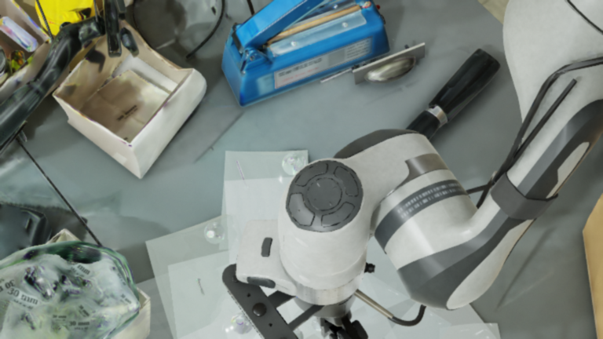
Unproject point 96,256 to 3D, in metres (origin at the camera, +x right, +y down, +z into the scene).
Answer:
(-0.234, 0.100, 1.265)

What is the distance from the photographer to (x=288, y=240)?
1.03 metres

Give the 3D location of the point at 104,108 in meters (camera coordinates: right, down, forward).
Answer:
(-0.254, -0.079, 1.439)

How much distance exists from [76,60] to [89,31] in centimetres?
11.9

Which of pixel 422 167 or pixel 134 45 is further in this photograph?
pixel 134 45

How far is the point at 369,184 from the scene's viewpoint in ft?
3.31

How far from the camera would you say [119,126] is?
4.679 ft

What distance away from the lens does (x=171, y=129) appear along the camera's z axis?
1413mm

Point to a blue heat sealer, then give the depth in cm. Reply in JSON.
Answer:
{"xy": [270, 64], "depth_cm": 141.3}

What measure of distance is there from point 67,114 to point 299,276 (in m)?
0.47

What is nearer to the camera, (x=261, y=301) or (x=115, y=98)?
(x=261, y=301)

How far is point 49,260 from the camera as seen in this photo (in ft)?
4.04

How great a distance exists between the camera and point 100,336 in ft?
3.96

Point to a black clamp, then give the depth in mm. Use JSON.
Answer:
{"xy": [67, 47], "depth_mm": 1348}

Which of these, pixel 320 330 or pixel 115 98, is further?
pixel 115 98

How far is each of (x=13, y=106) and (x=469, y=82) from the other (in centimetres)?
58.0

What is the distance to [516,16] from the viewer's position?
37.16 inches

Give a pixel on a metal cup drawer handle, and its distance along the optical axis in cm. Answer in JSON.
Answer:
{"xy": [393, 71], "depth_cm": 146.1}

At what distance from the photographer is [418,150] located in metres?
1.06

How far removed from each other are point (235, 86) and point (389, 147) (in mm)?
445

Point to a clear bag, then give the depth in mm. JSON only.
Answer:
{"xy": [199, 268], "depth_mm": 1349}
